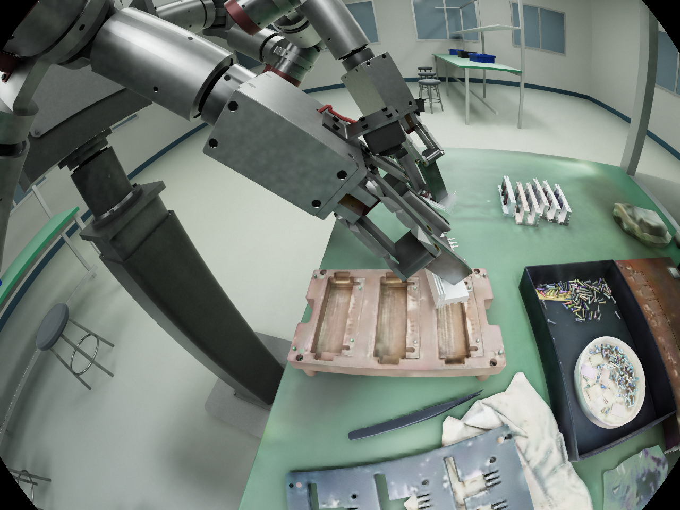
Which of the heat sink bar at (x=519, y=214) and the black tray at (x=566, y=332) is at the greater distance from the camera?
The heat sink bar
Which of the black tweezers at (x=420, y=416) and the rectangular plate at (x=441, y=493) is at the greater distance from the camera?
The black tweezers
Which of the spot at (x=153, y=490) and the spot at (x=240, y=13) is at the greater distance from the camera?
The spot at (x=153, y=490)
Which of the spot at (x=426, y=400) and the spot at (x=428, y=255) is at the greater distance from the camera?
The spot at (x=426, y=400)
Which of the spot at (x=209, y=344) and the spot at (x=584, y=407) is at the greater distance from the camera?
The spot at (x=209, y=344)
Depth reading at the spot at (x=230, y=235) (cm)?
~185.5 centimeters
